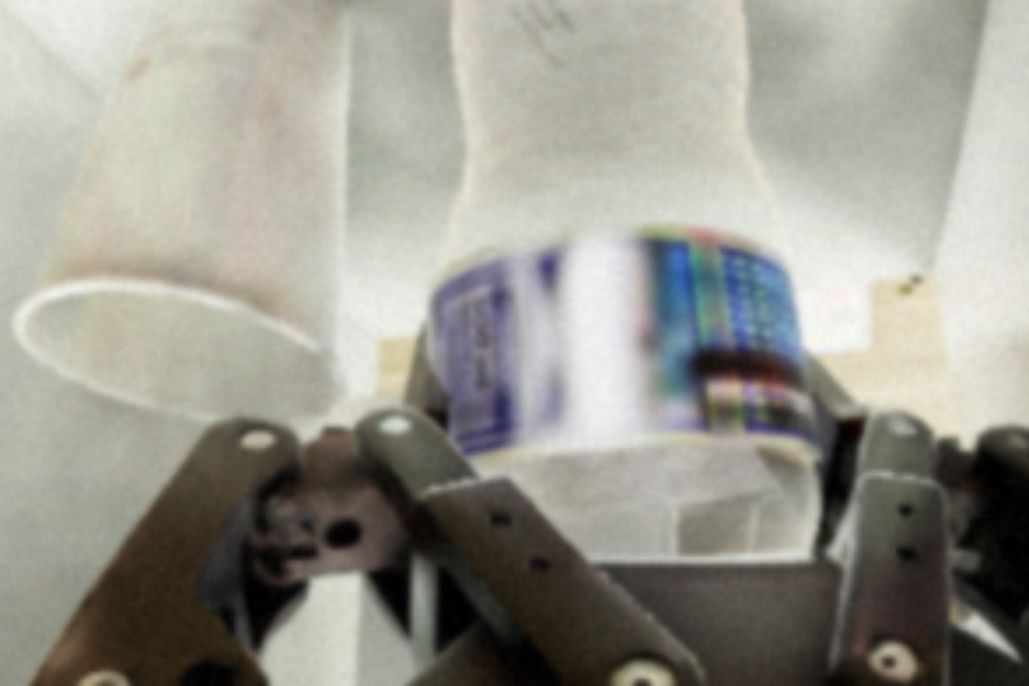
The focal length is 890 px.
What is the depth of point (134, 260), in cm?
17.0
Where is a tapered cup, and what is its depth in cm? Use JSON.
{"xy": [190, 187], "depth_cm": 18.2}
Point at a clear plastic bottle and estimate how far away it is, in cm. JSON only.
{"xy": [621, 190], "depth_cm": 13.3}
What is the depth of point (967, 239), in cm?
30.7
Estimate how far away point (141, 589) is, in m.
0.085
